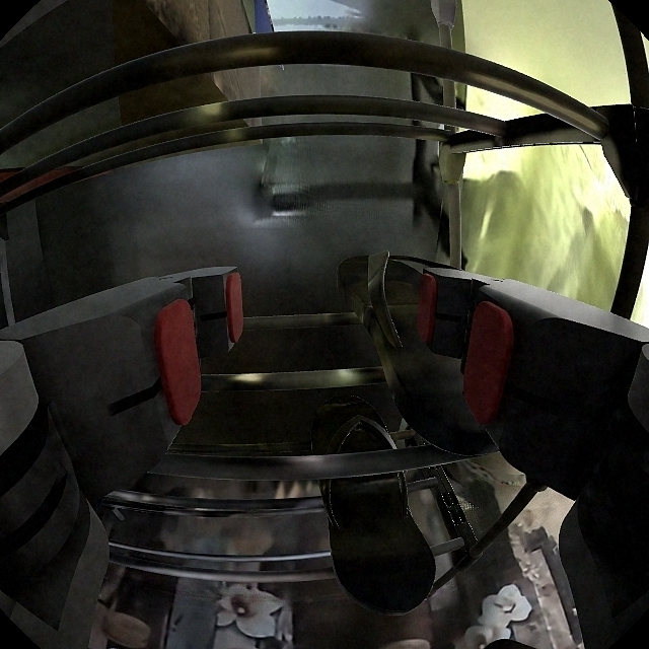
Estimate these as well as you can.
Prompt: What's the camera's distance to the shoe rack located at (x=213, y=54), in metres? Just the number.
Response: 0.058

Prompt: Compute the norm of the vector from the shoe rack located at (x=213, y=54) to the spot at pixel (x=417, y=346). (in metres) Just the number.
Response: 0.187

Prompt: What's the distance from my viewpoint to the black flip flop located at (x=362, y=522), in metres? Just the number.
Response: 0.228

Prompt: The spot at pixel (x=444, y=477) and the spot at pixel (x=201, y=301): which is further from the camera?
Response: spot at pixel (x=444, y=477)

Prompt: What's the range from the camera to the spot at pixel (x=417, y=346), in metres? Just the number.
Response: 0.189

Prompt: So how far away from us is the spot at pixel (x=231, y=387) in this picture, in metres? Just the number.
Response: 0.187

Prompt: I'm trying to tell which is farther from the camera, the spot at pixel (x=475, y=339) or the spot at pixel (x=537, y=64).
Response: spot at pixel (x=537, y=64)

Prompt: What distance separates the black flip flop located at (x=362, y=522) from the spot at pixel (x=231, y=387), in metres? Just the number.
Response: 0.174

